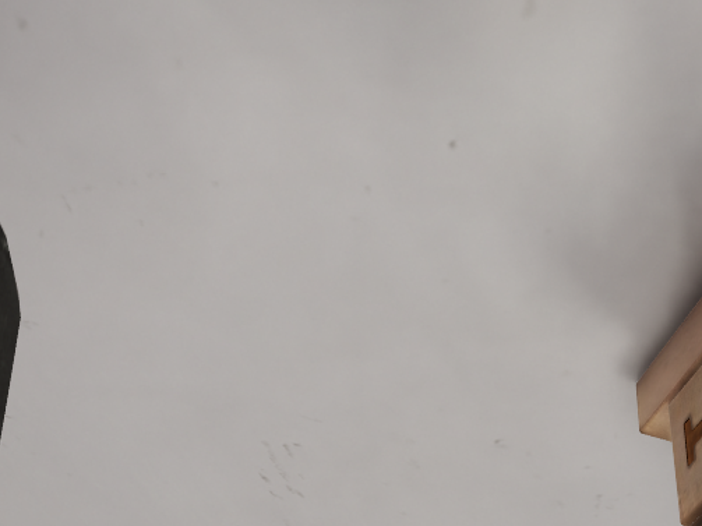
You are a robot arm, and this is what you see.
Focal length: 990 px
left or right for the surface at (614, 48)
right

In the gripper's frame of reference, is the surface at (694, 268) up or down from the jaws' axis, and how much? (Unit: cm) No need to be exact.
down by 5 cm

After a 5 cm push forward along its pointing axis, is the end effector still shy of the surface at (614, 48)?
yes

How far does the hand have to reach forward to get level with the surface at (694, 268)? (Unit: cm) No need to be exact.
11 cm

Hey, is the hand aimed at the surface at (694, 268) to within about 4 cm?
no

